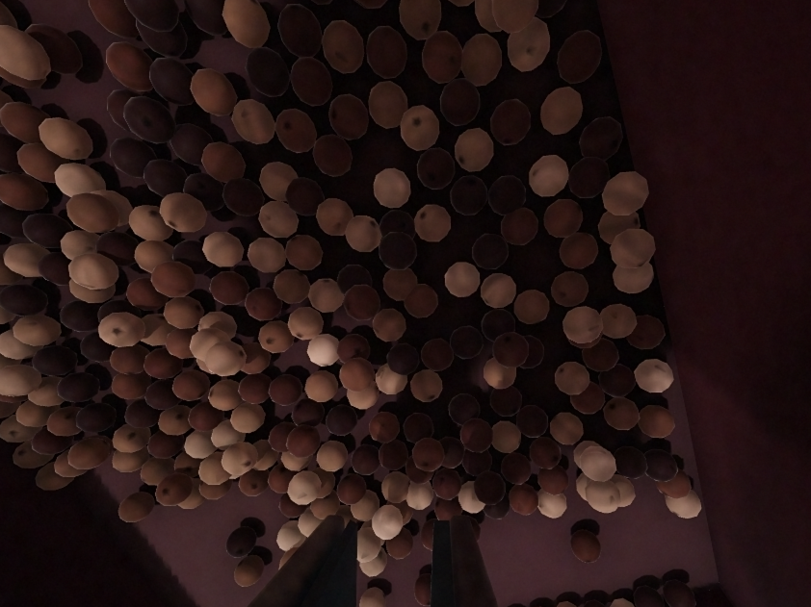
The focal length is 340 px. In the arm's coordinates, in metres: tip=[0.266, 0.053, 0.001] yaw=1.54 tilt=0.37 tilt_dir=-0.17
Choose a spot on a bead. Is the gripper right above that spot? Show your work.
Bead: pixel (662, 421)
Spot straight below the gripper: (414, 481)
Gap right in the picture ≈ 0.059 m
Gap up in the picture ≈ 0.021 m
Picture right, in the arm's axes = (cos(yaw), sin(yaw)) = (cos(1.54), sin(1.54)) = (0.031, 1.000)
Picture up, in the arm's axes = (-sin(yaw), cos(yaw)) = (-1.000, 0.031)
Move = gap right * picture right + gap up * picture up = 0.059 * (0.031, 1.000) + 0.021 * (-1.000, 0.031) = (-0.019, 0.060) m
Target = tip + move = (0.266, 0.053) + (-0.019, 0.060) = (0.247, 0.113) m
Length of the move = sqrt((-0.019)^2 + 0.060^2) = 0.063 m
Lined up (within 0.02 m)? 0.063 >= 0.02, so no
